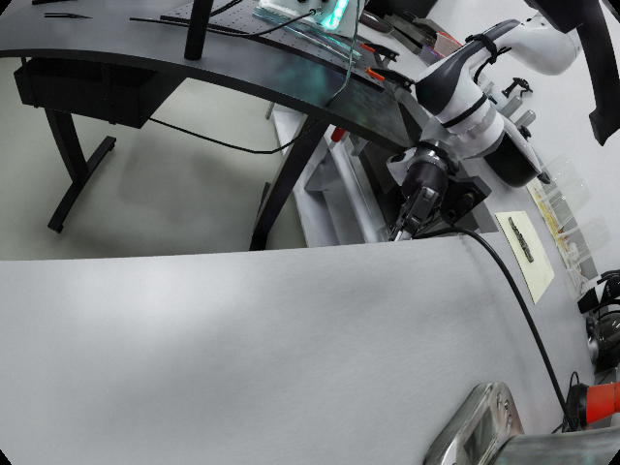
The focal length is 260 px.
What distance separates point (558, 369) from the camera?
319 millimetres

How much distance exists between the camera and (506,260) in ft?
1.258

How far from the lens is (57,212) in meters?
0.799

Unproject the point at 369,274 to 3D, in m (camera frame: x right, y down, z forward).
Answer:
(0.057, 0.040, 0.244)

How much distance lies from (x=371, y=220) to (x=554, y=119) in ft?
3.305

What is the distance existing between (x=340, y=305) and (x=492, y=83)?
1.410 m

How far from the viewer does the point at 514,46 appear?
0.812 feet

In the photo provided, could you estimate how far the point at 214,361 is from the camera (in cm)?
15.5

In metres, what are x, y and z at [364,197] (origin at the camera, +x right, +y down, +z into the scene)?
(0.194, -0.125, 0.904)

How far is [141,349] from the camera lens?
0.138 m

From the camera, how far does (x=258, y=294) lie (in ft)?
0.632

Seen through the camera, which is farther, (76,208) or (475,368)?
(76,208)

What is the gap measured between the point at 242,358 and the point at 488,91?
1537 millimetres

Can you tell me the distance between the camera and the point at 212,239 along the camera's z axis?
1158 millimetres

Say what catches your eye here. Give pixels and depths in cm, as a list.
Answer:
- black cable [542, 351]: 23.1 cm
- yellow sheet [539, 267]: 45.0 cm

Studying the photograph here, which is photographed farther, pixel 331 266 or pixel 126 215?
pixel 126 215

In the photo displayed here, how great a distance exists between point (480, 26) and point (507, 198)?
122.4 cm

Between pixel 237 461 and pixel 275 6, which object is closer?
pixel 237 461
